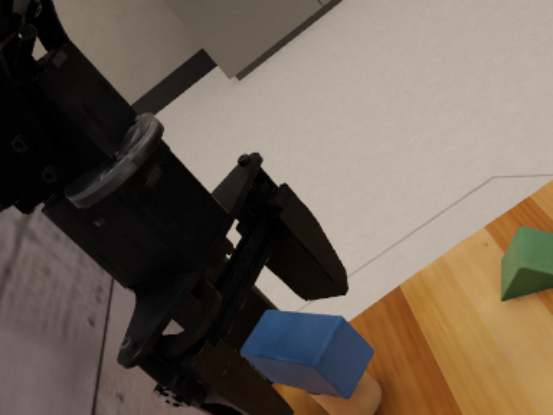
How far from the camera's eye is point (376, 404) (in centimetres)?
35.9

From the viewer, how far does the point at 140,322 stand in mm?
243

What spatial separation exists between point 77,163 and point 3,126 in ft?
0.081

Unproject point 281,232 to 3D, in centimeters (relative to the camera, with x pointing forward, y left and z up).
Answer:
(28.2, -0.2, -1.0)

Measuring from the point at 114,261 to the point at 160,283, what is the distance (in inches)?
0.81

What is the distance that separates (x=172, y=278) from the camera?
252 millimetres

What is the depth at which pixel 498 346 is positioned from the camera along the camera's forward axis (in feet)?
1.107

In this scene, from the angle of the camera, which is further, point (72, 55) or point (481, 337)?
point (481, 337)

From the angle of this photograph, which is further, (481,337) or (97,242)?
(481,337)

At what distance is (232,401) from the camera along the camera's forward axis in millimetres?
243

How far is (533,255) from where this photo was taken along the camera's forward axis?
342 millimetres

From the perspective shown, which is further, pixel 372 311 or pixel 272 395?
pixel 372 311

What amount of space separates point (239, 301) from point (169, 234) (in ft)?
0.136

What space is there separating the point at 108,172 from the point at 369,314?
0.760 feet

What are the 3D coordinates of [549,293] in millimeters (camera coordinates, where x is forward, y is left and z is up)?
(341, -132, -42)

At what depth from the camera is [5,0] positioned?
0.672 feet

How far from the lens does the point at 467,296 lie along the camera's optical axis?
14.77 inches

